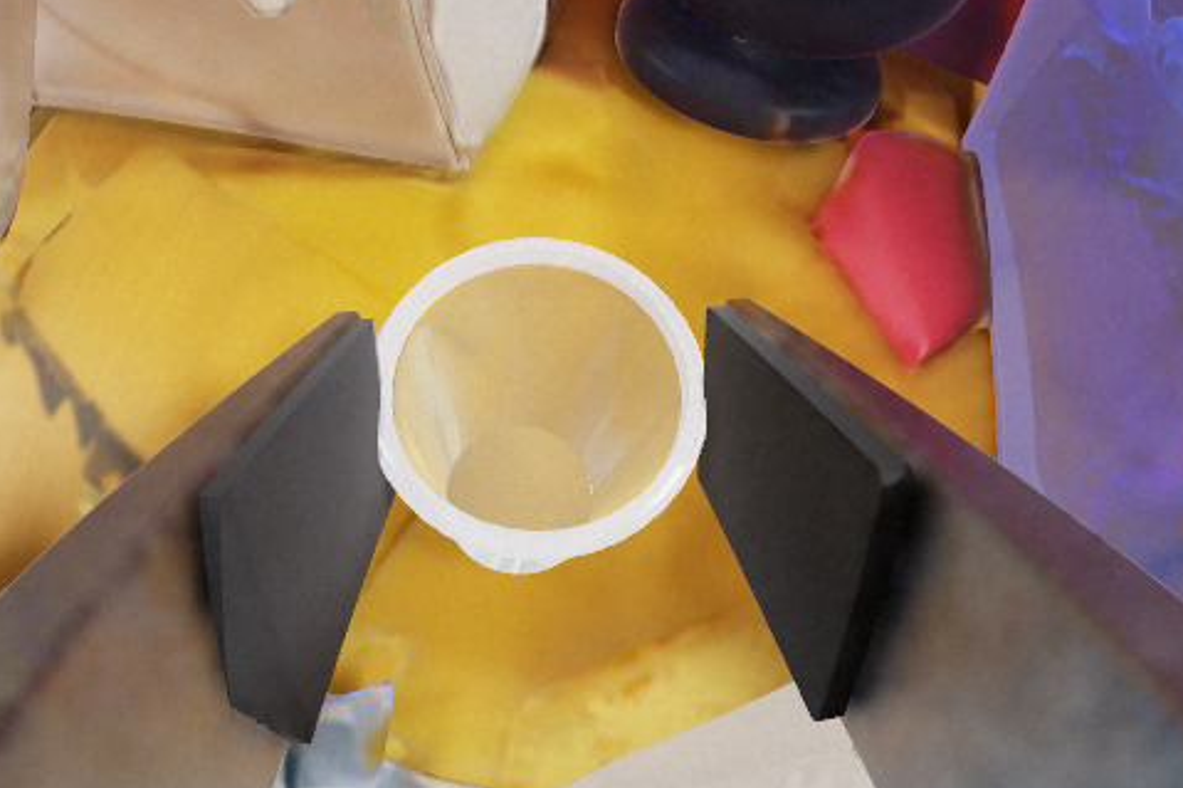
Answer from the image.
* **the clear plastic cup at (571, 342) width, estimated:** 5 cm
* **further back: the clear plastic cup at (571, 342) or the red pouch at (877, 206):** the red pouch
